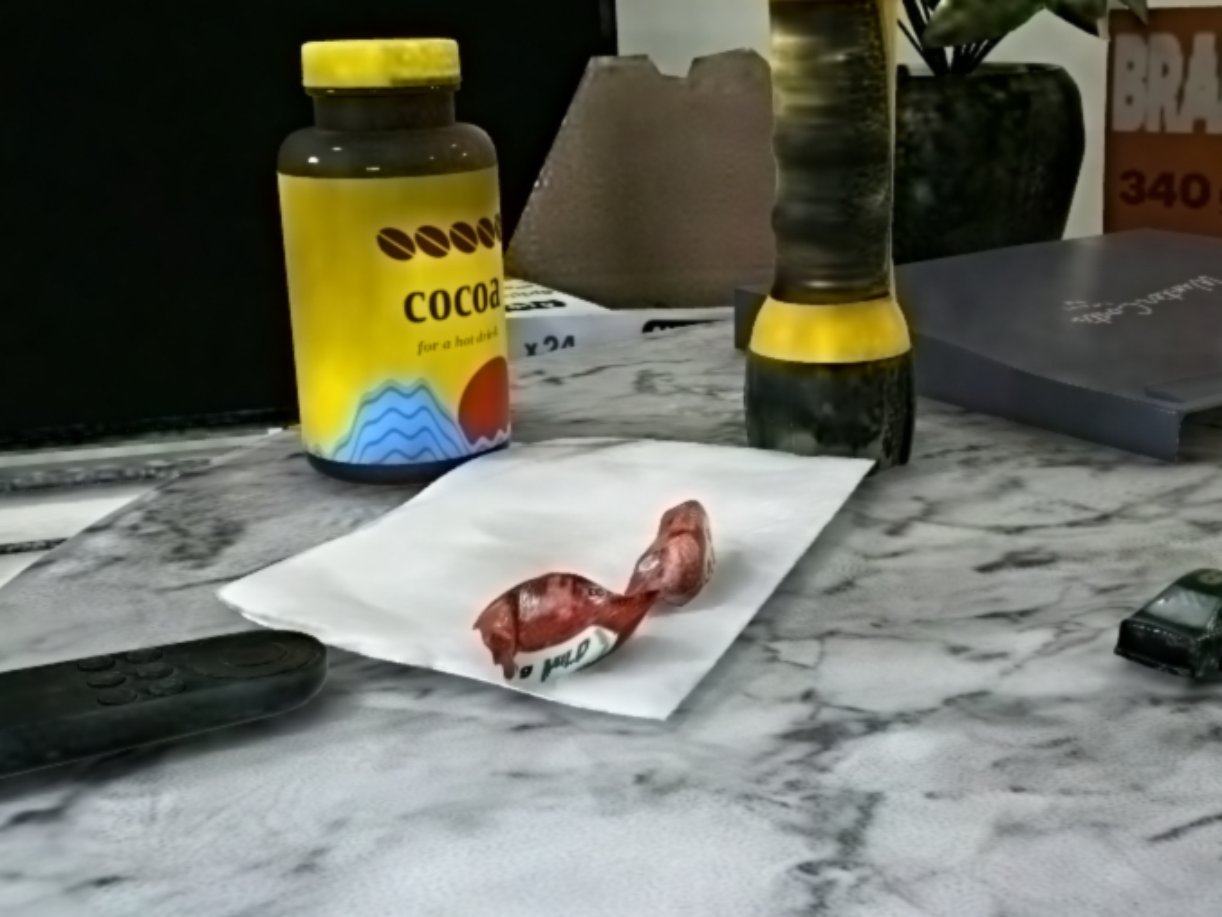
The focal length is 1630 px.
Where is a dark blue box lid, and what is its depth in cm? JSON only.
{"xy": [1156, 358], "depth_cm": 69.3}
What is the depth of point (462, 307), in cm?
59.6
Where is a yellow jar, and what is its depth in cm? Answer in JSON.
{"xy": [361, 289], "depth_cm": 58.3}
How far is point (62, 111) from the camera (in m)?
1.010
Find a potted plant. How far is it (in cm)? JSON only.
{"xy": [953, 185], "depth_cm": 105.1}
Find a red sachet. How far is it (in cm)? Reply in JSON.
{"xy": [679, 562], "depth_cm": 46.8}
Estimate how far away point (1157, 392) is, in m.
0.631
